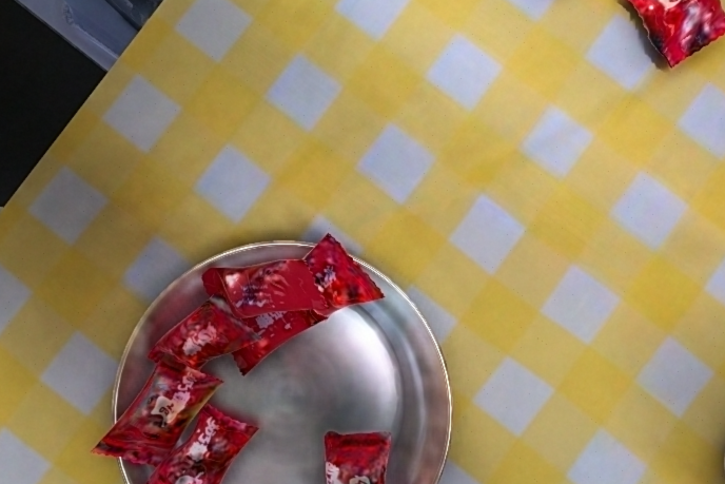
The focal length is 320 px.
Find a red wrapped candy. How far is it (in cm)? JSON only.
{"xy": [255, 287], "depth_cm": 12.3}
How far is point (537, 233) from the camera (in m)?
0.151
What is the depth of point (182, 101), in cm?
15.2
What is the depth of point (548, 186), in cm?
15.2
